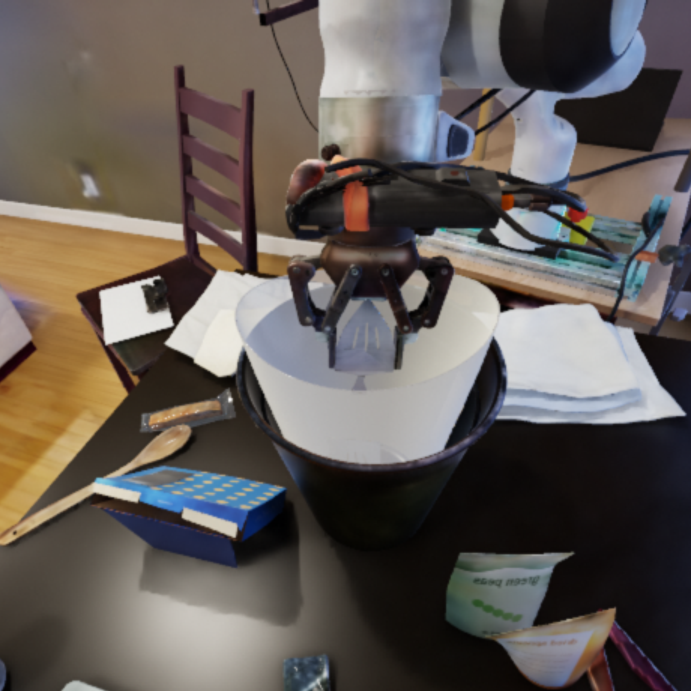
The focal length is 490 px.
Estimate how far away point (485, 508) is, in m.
0.68
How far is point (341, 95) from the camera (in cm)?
33.2
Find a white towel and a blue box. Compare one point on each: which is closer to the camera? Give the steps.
White towel: at (556, 383), depth ~ 80.8 cm
Blue box: at (224, 509), depth ~ 55.0 cm
Compare the depths: 55.0 < 80.8
Closer: blue box
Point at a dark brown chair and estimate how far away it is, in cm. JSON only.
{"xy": [194, 269], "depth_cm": 172.7}
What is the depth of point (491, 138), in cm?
164.3
